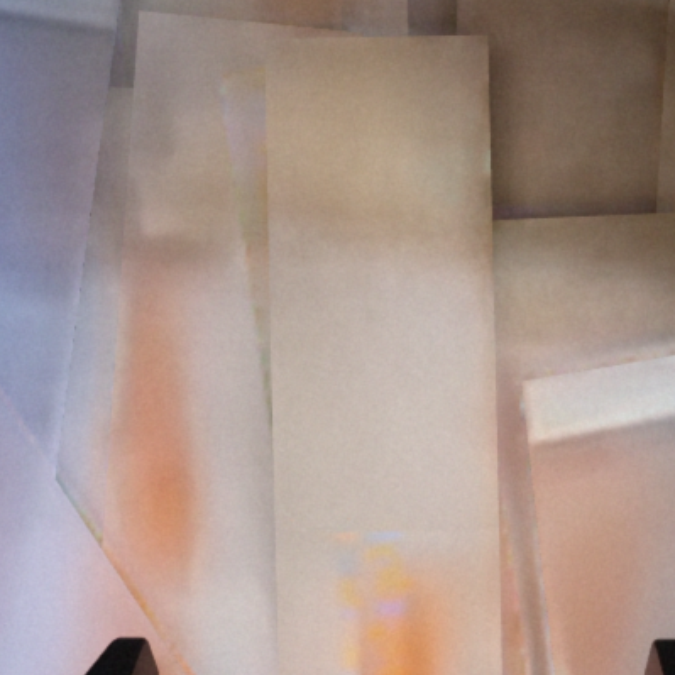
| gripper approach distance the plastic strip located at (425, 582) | 4.9 centimeters. |
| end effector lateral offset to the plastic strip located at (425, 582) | Right by 0.2 centimeters. |
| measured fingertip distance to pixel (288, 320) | 8.5 centimeters. |
